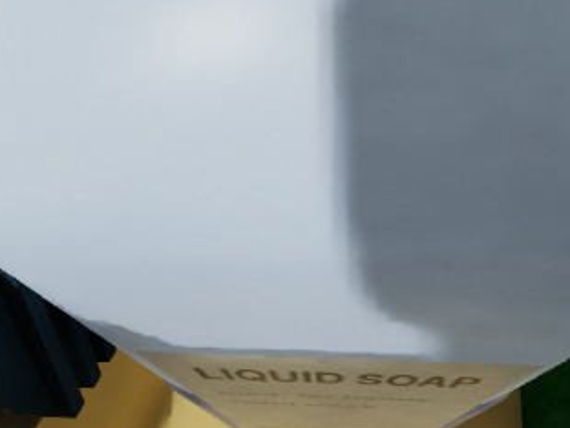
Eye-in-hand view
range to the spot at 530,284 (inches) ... 1.1
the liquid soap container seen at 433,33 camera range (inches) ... 0.9
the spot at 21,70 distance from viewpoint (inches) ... 1.1
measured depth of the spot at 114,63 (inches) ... 1.0
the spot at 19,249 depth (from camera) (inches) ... 1.3
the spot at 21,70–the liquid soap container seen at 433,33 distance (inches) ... 1.0
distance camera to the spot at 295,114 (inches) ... 1.0
